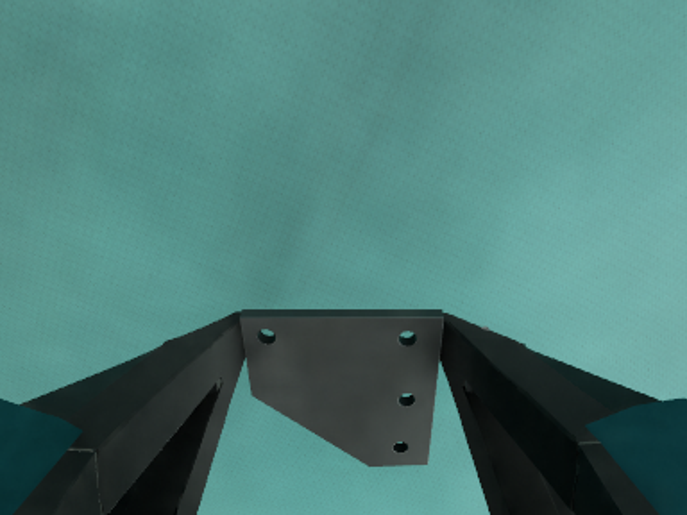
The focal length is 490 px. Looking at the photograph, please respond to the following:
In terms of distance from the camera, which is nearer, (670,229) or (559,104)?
(559,104)

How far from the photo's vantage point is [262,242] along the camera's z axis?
0.19 m

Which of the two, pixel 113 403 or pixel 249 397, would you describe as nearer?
pixel 113 403

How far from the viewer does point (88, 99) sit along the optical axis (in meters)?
0.16

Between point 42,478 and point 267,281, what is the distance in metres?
0.14

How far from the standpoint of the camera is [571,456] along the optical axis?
68 mm

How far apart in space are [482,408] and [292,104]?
110 millimetres

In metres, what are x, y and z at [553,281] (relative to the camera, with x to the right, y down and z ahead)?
(0.085, 0.010, 0.196)

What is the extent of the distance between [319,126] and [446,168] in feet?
0.15

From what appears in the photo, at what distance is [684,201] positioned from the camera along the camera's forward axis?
0.586ft

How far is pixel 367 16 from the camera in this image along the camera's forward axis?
149mm

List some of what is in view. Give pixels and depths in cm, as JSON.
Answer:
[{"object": "plate", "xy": [310, 358], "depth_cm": 13.3}]

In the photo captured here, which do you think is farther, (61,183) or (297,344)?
(61,183)

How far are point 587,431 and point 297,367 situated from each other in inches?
3.22

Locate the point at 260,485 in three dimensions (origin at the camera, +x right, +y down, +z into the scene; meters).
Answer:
(-0.044, 0.120, 0.257)

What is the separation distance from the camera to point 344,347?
131mm

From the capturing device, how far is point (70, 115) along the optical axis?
0.16 m

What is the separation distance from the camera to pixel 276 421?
234 millimetres
